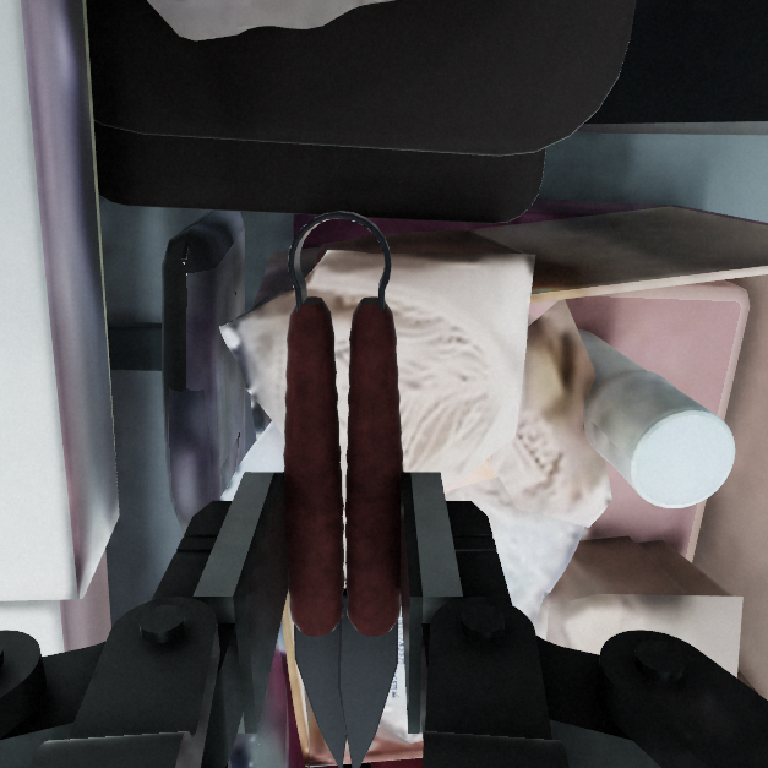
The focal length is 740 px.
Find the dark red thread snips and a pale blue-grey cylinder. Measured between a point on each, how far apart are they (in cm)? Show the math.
Dark red thread snips: pixel (365, 621), depth ≈ 12.8 cm
Pale blue-grey cylinder: pixel (682, 463), depth ≈ 42.0 cm
Difference in the image plane ≈ 17.3 cm
Depth difference = 42.0 - 12.8 = 29.2 cm
Distance = √(difference in the image plane² + depth difference²) = √(17.3² + 29.2²) = 33.9 cm
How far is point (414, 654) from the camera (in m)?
0.094
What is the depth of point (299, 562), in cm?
12.5
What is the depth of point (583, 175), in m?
0.919
